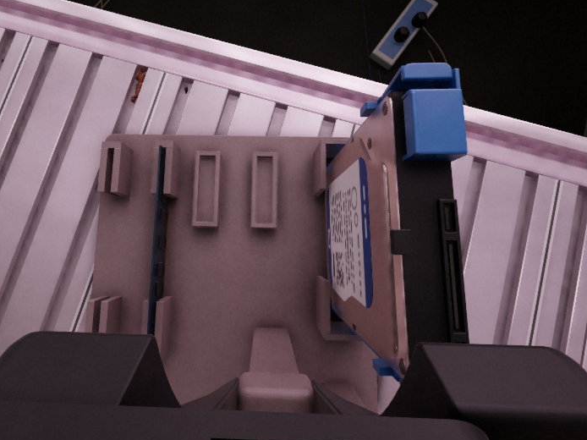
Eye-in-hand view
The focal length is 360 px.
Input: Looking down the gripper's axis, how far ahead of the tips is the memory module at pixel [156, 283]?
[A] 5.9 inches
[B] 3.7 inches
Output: [B] 3.7 inches
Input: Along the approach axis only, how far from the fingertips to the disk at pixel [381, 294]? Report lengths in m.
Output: 0.008 meters
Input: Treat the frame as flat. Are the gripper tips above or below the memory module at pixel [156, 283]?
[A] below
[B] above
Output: [A] below
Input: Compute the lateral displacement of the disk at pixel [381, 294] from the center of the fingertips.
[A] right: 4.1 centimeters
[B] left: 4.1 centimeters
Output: [A] right: 4.1 centimeters
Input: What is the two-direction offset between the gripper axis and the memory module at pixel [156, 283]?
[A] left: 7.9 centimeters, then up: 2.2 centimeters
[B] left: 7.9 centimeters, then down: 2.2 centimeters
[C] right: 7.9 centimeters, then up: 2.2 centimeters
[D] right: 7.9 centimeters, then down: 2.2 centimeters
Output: [B] left: 7.9 centimeters, then down: 2.2 centimeters
